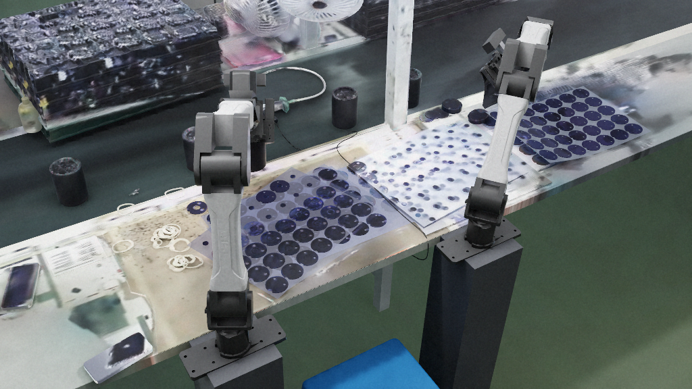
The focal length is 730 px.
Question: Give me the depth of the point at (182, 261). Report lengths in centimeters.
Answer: Estimated at 158 cm.

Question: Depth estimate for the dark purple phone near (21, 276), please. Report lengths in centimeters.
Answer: About 153 cm.

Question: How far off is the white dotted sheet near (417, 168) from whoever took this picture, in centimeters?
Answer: About 185 cm.

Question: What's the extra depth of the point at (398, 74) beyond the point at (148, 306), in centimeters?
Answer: Estimated 41 cm.

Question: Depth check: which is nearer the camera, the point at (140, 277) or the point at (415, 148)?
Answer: The nearer one is the point at (140, 277).

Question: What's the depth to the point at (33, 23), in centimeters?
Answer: About 206 cm.

